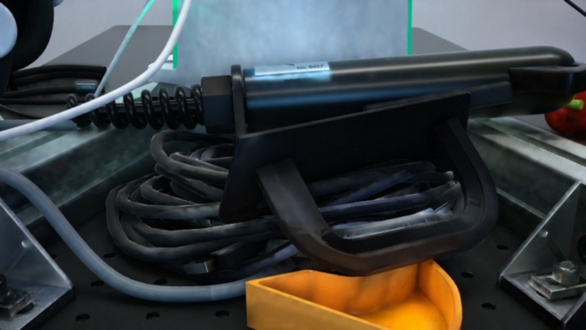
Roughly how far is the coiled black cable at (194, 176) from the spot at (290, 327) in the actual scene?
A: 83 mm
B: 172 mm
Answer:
A
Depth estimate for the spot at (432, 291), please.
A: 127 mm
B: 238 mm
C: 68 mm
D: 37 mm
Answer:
B
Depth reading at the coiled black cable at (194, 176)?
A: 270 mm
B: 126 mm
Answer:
A
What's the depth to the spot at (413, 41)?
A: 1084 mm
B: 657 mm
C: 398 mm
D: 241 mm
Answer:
A
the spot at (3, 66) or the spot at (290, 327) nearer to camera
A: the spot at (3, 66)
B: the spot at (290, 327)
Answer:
B
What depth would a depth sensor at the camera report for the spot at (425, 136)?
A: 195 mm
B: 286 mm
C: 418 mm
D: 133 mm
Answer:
B
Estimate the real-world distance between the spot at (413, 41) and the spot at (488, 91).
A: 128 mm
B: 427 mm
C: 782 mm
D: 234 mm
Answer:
C
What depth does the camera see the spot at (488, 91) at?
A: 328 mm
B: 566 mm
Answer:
A
